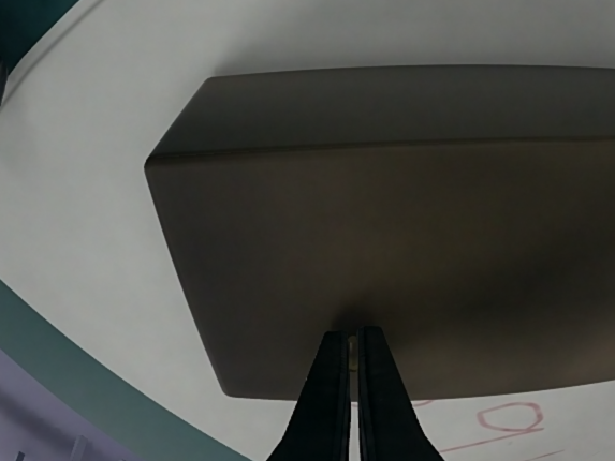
**Give me the difference in range between the spot at (611, 65) and the spot at (465, 109), the first being farther.
A: 0.010 meters B: 0.021 meters C: 0.041 meters D: 0.005 meters**
B

**Give me the difference in range between the spot at (135, 385) and the spot at (591, 74), the first being farther.
A: 0.107 meters B: 0.067 meters C: 0.170 meters D: 0.271 meters**
A

**How far does the spot at (538, 17) lie from the point of view of this shot?
A: 0.181 meters B: 0.329 meters C: 0.099 meters**
C

**How far back from the lens is the spot at (550, 174)?
A: 0.007 meters B: 0.034 meters C: 0.016 meters D: 0.075 meters**
D

